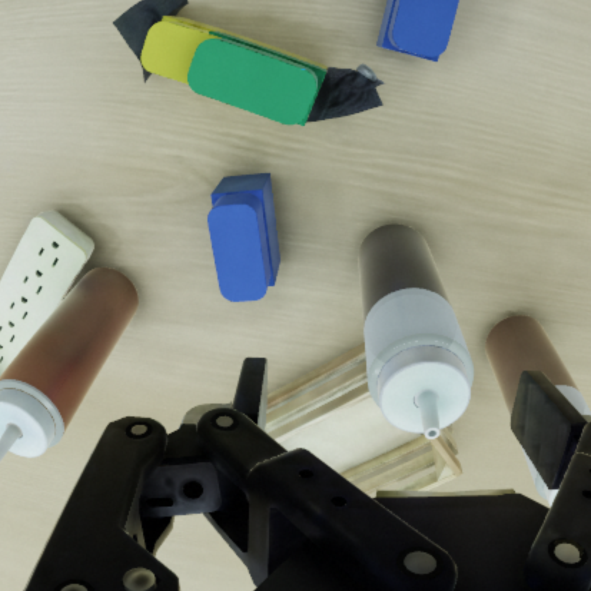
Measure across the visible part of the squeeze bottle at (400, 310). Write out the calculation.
Physical size ~ 4.4 cm
Endpoints: (363, 319), (449, 300)
Size in the image = sqrt((449 - 363)**2 + (319 - 300)**2) = 88 px
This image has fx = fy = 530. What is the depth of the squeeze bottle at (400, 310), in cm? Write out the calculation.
Distance from the camera = focal length * physical size / size in the image = 530 * 4.4 / 88 = 26.5 cm
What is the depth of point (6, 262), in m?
0.368
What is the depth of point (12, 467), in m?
0.494
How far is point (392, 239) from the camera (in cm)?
31.1
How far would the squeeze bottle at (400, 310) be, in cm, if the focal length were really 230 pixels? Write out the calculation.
Distance from the camera = focal length * physical size / size in the image = 230 * 4.4 / 88 = 11.5 cm
